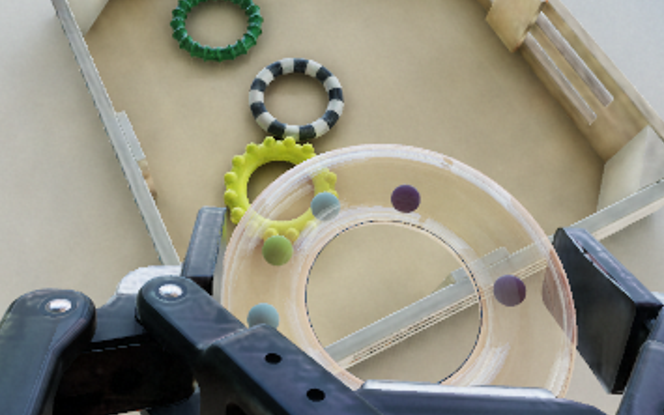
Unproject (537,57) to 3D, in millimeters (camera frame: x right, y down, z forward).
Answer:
(134, -100, 428)

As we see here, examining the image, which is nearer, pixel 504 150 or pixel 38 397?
pixel 38 397

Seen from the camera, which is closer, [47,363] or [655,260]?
[47,363]

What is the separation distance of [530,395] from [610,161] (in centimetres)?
33.6

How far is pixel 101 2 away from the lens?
41.5 cm

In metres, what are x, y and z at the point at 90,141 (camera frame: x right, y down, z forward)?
(-0.151, -0.041, 0.385)

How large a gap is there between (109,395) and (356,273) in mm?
262

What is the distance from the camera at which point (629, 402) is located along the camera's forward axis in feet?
0.30

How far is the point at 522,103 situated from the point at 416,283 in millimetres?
145

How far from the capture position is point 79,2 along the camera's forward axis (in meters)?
0.39

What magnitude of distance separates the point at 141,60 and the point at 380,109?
16.0 cm

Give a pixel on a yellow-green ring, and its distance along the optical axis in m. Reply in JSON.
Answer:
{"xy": [288, 152], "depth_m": 0.381}

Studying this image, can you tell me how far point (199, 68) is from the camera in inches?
16.09

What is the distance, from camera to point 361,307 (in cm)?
36.0

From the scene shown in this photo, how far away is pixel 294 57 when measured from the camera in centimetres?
42.0

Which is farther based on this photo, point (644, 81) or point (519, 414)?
point (644, 81)

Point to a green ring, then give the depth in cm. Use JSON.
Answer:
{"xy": [184, 43], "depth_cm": 40.6}

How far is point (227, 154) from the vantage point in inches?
15.23

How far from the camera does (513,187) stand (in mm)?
399
